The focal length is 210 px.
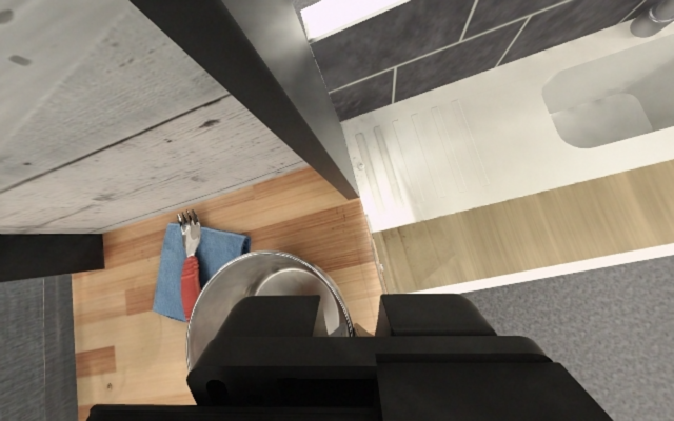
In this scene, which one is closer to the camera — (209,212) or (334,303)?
(334,303)

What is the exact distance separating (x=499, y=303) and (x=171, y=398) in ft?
2.785

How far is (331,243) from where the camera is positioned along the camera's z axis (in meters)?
0.211

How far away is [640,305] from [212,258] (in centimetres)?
110.9

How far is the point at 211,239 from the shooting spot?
0.232 m

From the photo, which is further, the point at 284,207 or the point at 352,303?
the point at 284,207

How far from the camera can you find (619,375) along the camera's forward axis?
604mm

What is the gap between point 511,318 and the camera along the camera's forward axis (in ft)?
2.206

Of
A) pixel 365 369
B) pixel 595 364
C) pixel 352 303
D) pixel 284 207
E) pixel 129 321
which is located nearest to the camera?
pixel 365 369

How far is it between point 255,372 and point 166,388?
317 mm

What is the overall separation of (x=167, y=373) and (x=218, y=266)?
0.447 ft

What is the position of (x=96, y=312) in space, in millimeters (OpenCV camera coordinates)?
(-305, 129, 266)

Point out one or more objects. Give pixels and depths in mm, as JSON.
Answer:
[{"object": "fork", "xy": [193, 291], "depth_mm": 213}]

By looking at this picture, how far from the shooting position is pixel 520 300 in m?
0.672

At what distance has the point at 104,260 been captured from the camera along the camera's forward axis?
27.2 centimetres

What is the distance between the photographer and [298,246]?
0.715 ft

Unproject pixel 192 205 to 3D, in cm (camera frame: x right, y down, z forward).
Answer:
(-17.3, -0.6, 25.1)

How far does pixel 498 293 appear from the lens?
68.7 cm
